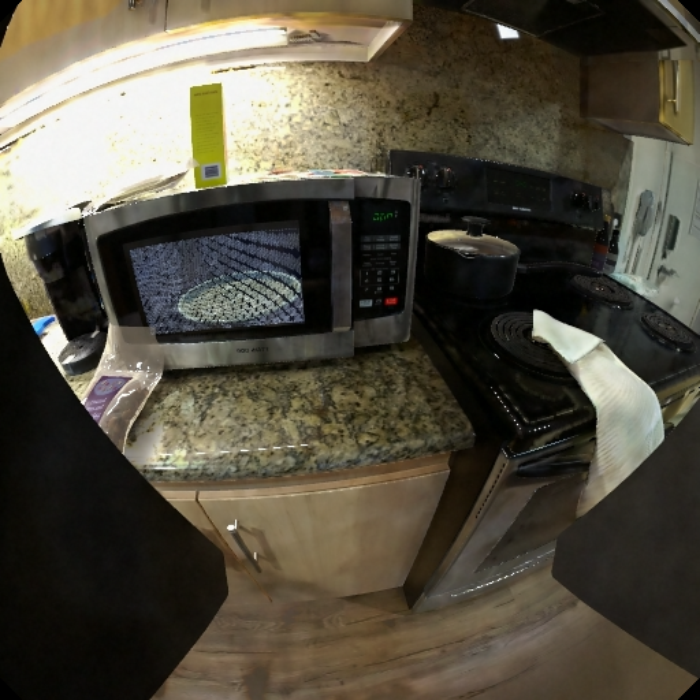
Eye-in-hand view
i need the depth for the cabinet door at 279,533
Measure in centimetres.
approximately 51.7 cm
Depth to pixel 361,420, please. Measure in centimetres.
approximately 43.0 cm
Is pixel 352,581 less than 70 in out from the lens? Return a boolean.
true
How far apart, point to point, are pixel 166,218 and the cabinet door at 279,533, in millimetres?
approximately 534 mm
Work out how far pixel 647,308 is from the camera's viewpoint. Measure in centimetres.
approximately 64.5 cm
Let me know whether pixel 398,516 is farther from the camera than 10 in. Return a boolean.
true
